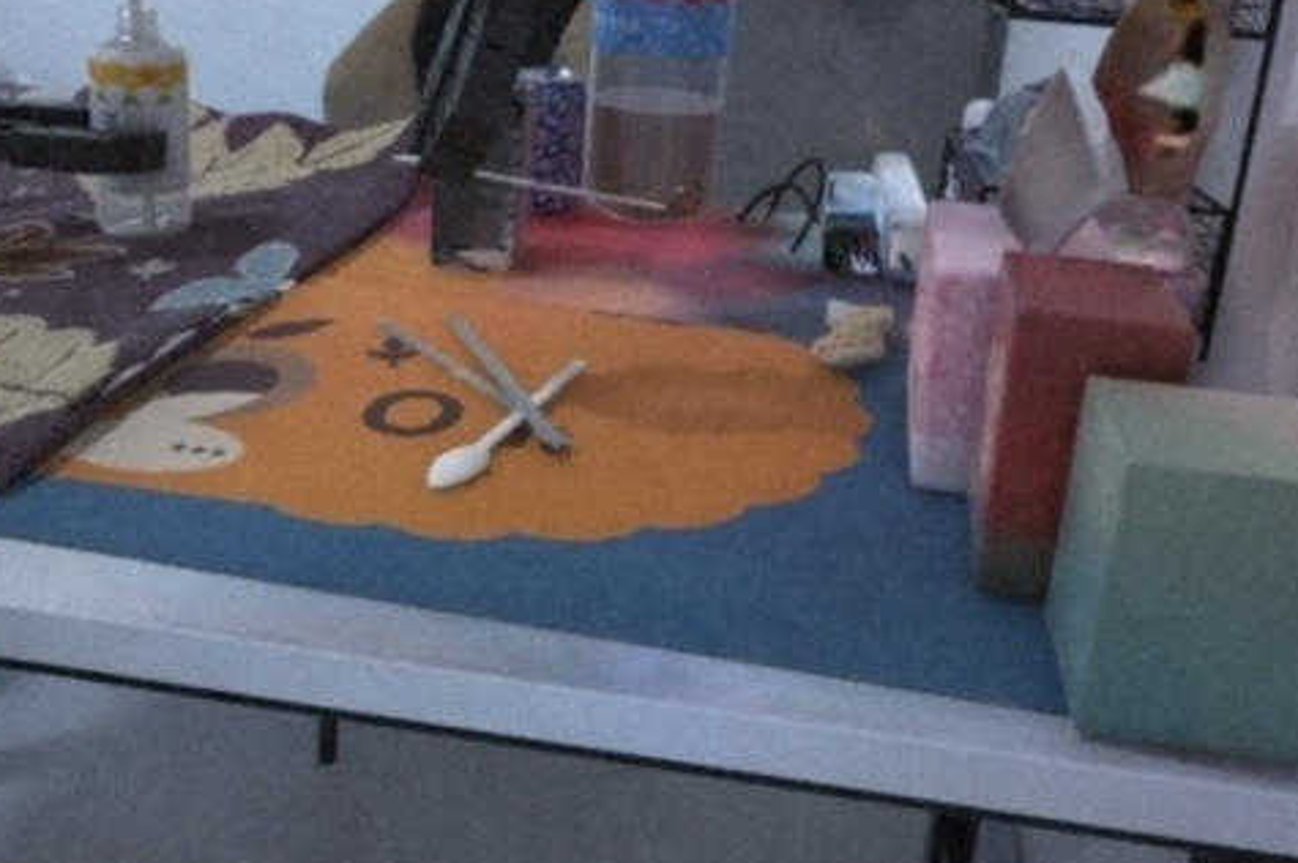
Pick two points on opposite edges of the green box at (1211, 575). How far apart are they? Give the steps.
Real size ≈ 12.4 cm
Opposite edges: (1182, 745), (1244, 393)
Size in pixels = √((1244 - 1182)² + (745 - 393)²) = 357 px
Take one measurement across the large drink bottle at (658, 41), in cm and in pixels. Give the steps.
Real size ≈ 10.6 cm
Opposite edges: (593, 35), (729, 48)
Size in pixels = √((729 - 593)² + (48 - 35)²) = 137 px
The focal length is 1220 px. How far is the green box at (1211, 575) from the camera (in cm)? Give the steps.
Depth = focal length × real size / size in pixels = 1220 × 12.4 / 357 = 42.4 cm
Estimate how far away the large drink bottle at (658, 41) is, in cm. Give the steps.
Depth = focal length × real size / size in pixels = 1220 × 10.6 / 137 = 94.4 cm
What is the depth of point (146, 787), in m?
1.362
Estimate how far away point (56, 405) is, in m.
0.578
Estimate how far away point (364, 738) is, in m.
1.459
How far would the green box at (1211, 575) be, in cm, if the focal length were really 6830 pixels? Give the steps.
Depth = focal length × real size / size in pixels = 6830 × 12.4 / 357 = 237.2 cm
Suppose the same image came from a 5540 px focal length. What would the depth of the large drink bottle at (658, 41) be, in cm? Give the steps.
Depth = focal length × real size / size in pixels = 5540 × 10.6 / 137 = 428.6 cm
